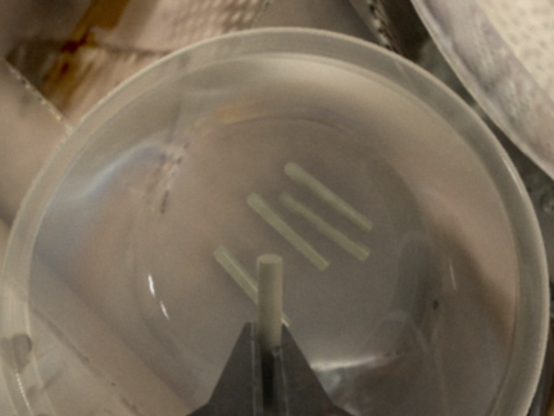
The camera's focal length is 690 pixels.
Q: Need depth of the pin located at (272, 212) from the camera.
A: 19.7 cm
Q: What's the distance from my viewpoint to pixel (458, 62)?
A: 10.8 cm
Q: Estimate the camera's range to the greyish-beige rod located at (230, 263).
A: 19.8 cm
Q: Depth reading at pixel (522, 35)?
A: 18.6 cm
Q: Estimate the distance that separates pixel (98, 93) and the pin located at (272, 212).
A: 6.5 cm
